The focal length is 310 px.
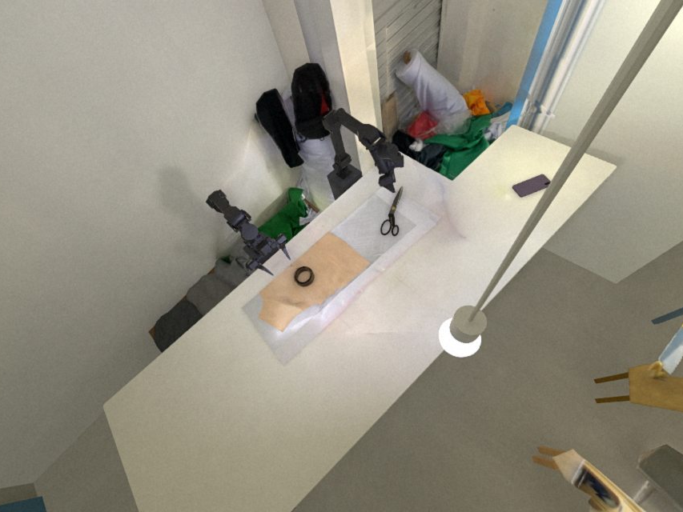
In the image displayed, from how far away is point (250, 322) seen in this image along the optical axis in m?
1.398

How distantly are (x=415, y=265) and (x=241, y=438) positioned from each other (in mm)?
1010

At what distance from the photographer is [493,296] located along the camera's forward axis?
1259 millimetres

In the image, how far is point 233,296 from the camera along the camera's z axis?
4.851ft

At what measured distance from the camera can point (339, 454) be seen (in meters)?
1.099

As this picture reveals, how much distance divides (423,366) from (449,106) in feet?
7.003

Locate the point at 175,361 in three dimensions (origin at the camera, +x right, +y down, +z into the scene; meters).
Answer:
(-0.772, 0.490, 1.377)

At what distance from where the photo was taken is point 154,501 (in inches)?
44.48

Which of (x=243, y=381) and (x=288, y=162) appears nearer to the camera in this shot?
(x=243, y=381)

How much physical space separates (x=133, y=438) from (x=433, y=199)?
172.1 centimetres

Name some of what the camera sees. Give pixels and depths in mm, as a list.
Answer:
- black bag (309, 85): 1813 mm
- white roll (415, 73): 2261 mm
- red cloth (419, 122): 2618 mm
- white sheet (358, 226): 1525 mm

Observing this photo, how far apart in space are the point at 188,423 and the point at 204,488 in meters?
0.245

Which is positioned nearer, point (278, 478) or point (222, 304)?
point (278, 478)

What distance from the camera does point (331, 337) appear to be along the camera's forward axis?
129.9 cm

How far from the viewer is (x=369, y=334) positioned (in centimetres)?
127.6

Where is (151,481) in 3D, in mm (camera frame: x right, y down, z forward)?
(-750, 891, 1163)

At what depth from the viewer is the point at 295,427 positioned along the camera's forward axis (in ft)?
3.819

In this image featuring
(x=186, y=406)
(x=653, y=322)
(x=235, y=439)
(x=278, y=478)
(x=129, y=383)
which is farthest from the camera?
(x=653, y=322)
